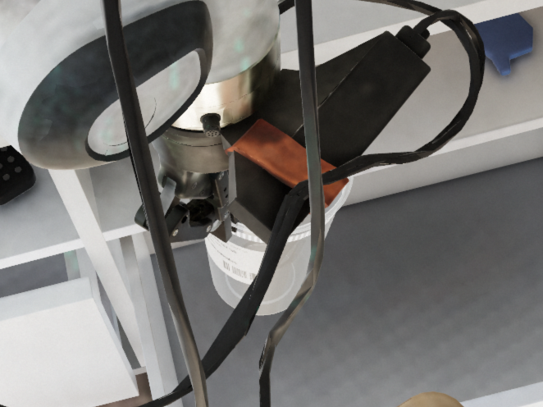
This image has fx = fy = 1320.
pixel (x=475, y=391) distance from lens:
138 centimeters
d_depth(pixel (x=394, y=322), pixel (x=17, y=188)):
23 centimeters
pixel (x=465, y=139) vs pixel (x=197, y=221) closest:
pixel (x=197, y=221)
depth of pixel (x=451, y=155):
145 centimeters
